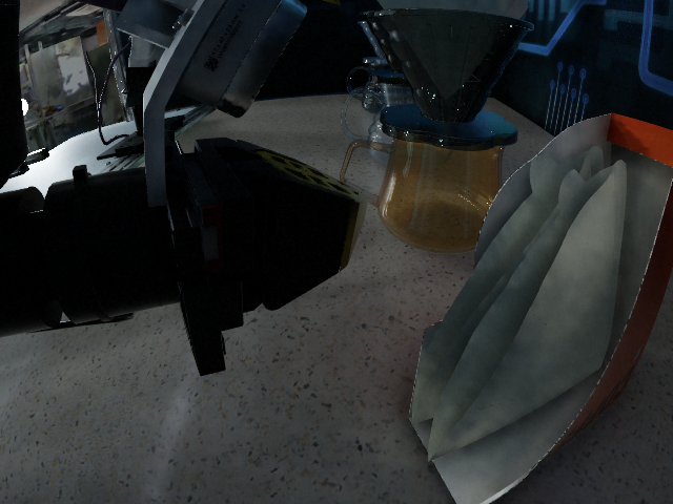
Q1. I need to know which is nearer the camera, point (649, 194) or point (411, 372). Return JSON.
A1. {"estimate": "point (649, 194)"}

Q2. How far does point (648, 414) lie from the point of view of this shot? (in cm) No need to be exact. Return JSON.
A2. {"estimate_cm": 12}

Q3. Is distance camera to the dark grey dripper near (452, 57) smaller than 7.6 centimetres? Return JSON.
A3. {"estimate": false}

